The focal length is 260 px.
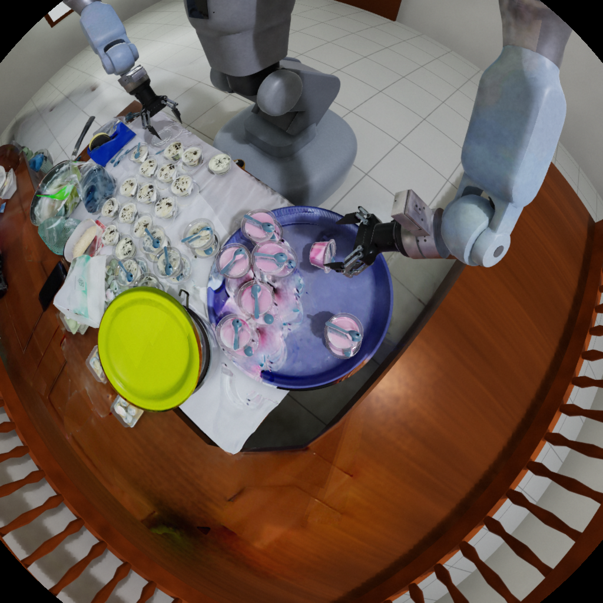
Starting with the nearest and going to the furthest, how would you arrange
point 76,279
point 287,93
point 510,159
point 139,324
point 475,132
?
point 510,159 < point 475,132 < point 139,324 < point 76,279 < point 287,93

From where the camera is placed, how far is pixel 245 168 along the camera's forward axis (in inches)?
34.59

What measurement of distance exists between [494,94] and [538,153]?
79 mm

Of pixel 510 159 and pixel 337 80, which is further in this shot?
pixel 337 80

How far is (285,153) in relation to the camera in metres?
0.85

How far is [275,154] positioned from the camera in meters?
0.85

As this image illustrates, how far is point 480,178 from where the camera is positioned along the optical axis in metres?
0.24

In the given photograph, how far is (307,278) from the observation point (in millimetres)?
638

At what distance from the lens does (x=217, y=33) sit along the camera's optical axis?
0.33m

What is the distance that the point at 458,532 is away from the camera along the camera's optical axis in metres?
0.51

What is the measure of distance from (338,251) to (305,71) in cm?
55.1

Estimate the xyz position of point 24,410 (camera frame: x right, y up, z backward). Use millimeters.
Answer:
(-1111, -436, -572)

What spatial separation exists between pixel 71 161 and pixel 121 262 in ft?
1.93

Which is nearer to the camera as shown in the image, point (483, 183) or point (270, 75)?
point (483, 183)

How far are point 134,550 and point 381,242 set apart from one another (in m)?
1.23

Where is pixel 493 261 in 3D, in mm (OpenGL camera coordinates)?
(249, 52, -278)

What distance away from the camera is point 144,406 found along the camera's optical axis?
1.419ft
